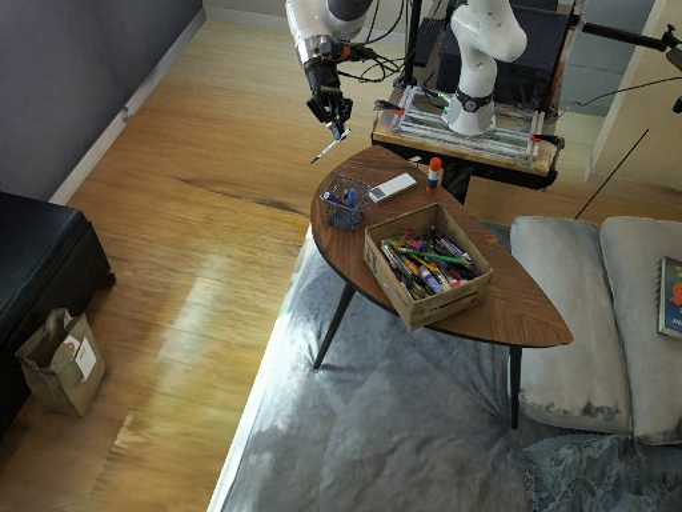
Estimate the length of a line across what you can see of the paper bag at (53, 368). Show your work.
Actual size: about 26.6 cm
Edge pixels: (26, 380), (99, 351)
Size in the image = sqrt((99 - 26)^2 + (380 - 351)^2) = 79 px
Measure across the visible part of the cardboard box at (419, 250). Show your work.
Actual size: about 25.8 cm
Edge pixels: (398, 216), (458, 311)
Size in the image = sqrt((458 - 398)^2 + (311 - 216)^2) = 112 px
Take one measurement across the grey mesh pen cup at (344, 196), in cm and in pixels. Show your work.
Actual size: about 12.9 cm
Edge pixels: (335, 227), (351, 178)
Size in the image = sqrt((351 - 335)^2 + (227 - 178)^2) = 52 px
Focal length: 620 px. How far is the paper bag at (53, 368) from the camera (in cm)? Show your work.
Depth = focal length * actual size / size in the image = 620 * 26.6 / 79 = 208.8 cm
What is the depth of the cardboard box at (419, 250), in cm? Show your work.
Depth = focal length * actual size / size in the image = 620 * 25.8 / 112 = 142.8 cm
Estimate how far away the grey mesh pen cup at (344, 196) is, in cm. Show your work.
Depth = focal length * actual size / size in the image = 620 * 12.9 / 52 = 153.8 cm
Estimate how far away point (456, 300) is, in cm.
132.0
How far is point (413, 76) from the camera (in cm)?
236.3
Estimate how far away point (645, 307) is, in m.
1.67
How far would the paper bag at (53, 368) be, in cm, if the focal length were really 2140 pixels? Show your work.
Depth = focal length * actual size / size in the image = 2140 * 26.6 / 79 = 720.6 cm
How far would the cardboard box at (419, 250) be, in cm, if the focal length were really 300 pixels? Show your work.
Depth = focal length * actual size / size in the image = 300 * 25.8 / 112 = 69.1 cm
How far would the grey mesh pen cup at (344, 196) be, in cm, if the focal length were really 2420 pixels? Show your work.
Depth = focal length * actual size / size in the image = 2420 * 12.9 / 52 = 600.3 cm
